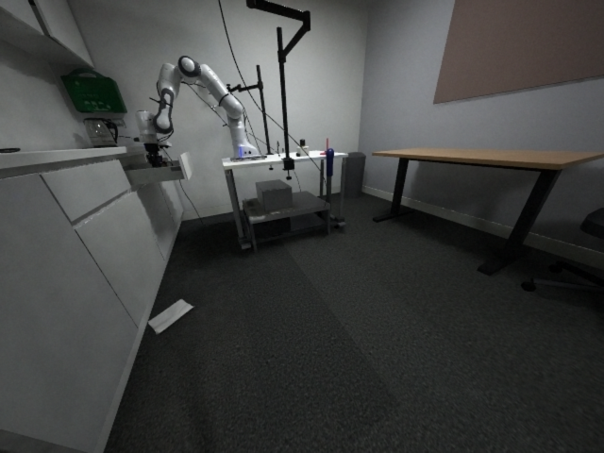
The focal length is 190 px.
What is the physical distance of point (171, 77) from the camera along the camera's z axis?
113.9 centimetres

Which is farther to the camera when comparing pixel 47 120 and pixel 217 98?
pixel 47 120

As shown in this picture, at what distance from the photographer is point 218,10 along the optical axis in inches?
71.93

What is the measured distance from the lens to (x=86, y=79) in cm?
159.1

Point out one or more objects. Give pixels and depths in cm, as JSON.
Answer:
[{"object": "grey box", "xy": [270, 192], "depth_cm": 157.1}, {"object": "counter drawer", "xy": [135, 176], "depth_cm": 113.5}, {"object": "wall door", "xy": [66, 33], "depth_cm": 132.0}, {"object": "base door", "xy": [135, 272], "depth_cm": 94.4}, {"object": "clear glass kettle", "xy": [96, 125], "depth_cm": 158.1}]

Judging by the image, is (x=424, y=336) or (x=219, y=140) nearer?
(x=424, y=336)

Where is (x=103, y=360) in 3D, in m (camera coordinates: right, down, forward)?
(-0.662, 0.448, 0.620)

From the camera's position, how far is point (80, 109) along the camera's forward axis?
1.638m

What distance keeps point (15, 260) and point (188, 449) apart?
28.91 inches

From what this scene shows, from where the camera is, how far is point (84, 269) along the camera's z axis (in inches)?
24.99

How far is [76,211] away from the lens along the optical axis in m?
0.664

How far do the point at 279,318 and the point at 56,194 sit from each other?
100.1 cm

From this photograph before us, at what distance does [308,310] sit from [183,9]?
2825mm

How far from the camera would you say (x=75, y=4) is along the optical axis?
148.4cm

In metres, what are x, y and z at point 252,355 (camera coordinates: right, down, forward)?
(-0.229, 0.595, 0.859)

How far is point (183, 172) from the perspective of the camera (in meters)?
1.207

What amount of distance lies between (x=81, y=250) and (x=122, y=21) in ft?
7.358

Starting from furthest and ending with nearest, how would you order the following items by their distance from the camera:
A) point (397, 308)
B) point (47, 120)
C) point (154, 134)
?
1. point (47, 120)
2. point (154, 134)
3. point (397, 308)
